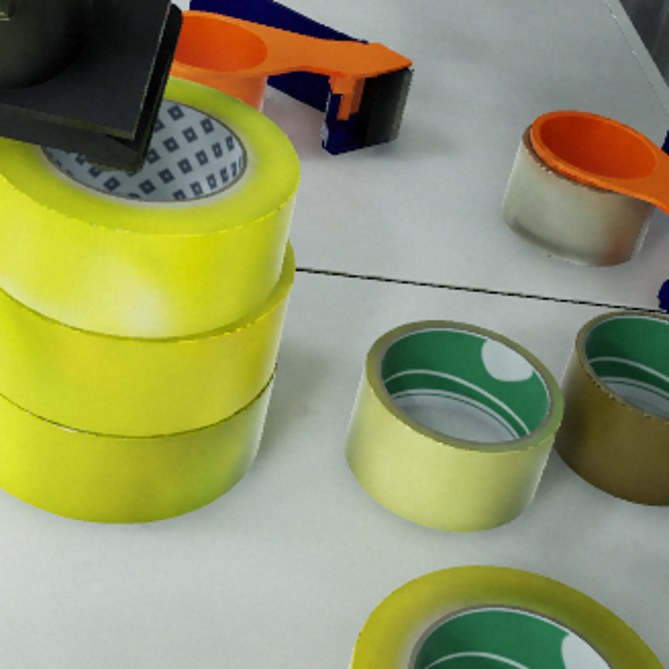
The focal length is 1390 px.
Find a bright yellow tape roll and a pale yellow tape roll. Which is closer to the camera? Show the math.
Bright yellow tape roll: at (119, 480), depth ≈ 55.2 cm
Pale yellow tape roll: at (427, 372), depth ≈ 65.9 cm
Compare the depths: 55.2 < 65.9
Answer: bright yellow tape roll
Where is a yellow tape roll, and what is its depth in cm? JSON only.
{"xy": [80, 396], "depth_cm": 53.0}
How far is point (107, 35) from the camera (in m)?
0.471
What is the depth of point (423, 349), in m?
0.649
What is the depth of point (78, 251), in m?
0.497
